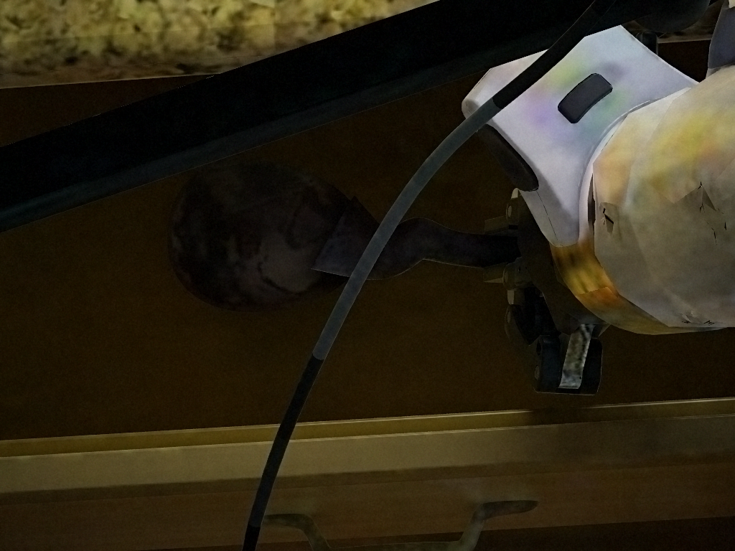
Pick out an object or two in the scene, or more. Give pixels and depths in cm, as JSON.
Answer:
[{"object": "spoon", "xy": [278, 252], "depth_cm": 108.1}]

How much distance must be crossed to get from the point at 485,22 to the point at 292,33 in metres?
0.320

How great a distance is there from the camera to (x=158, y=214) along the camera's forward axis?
1153mm

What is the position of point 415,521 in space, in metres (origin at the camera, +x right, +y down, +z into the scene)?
(0.022, 0.114, 1.084)

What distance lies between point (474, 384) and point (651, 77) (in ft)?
0.933

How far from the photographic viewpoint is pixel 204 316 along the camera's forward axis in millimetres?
1138

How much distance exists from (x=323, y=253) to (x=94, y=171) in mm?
402

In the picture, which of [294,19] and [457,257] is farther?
[457,257]

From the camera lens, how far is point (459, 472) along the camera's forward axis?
980 millimetres

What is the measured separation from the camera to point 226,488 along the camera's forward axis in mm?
987

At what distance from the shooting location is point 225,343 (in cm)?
113.3

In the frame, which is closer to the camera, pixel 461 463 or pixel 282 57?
pixel 282 57

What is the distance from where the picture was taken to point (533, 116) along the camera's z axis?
865 millimetres

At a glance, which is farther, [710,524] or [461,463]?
[710,524]

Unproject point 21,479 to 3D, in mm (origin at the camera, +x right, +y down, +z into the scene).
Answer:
(-146, 86, 985)

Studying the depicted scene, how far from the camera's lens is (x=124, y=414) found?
44.38 inches

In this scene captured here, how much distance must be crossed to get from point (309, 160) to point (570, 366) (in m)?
0.228

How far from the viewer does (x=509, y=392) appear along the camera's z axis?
1.119 meters
